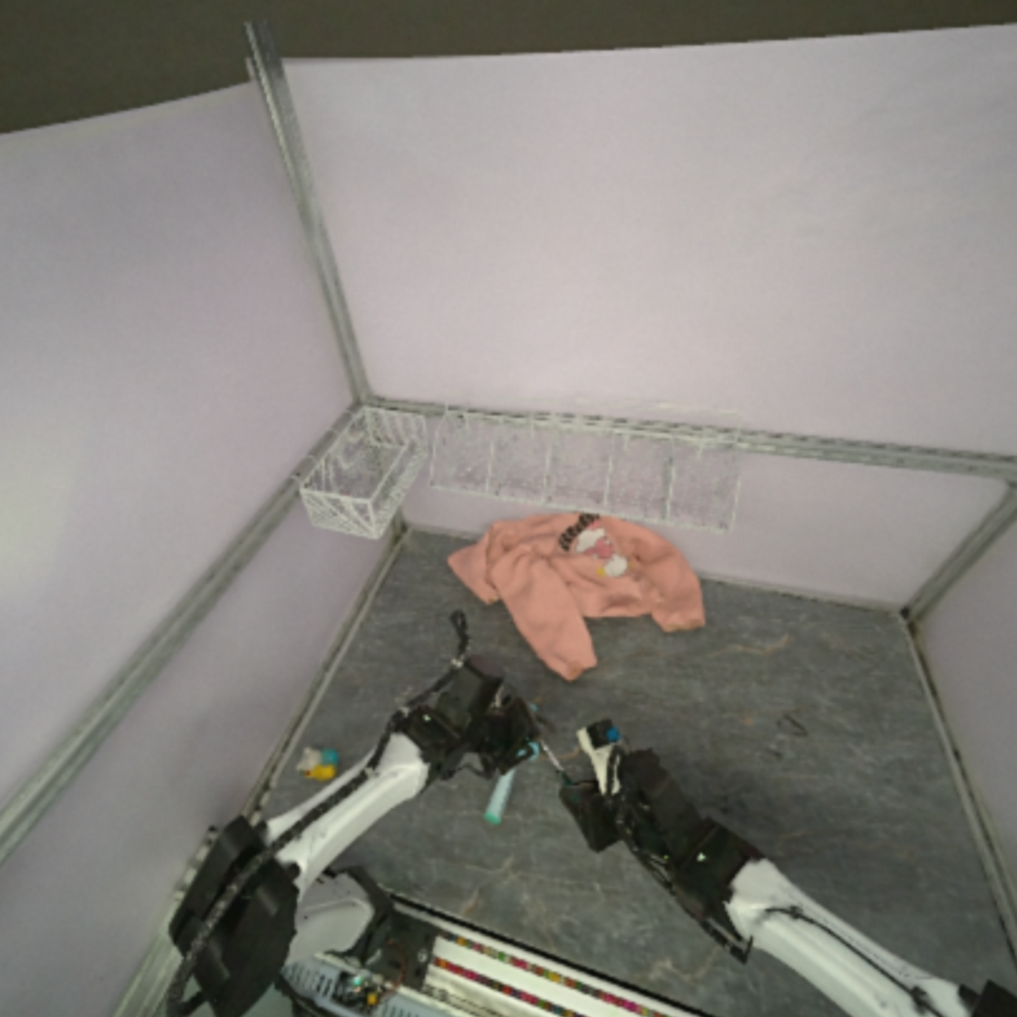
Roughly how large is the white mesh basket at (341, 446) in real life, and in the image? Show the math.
True size ≈ 28.5 cm
Edge pixels: (327, 528), (396, 410)
Size in the image = sqrt((396 - 327)^2 + (528 - 410)^2) = 137 px
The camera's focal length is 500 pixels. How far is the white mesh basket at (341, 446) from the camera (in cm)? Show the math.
Distance from the camera = focal length * true size / size in the image = 500 * 28.5 / 137 = 104.0 cm
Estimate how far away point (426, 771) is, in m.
0.57
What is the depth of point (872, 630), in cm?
101.5
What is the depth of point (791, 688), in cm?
94.1
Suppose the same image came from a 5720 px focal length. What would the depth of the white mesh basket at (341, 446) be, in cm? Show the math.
Distance from the camera = focal length * true size / size in the image = 5720 * 28.5 / 137 = 1189.9 cm
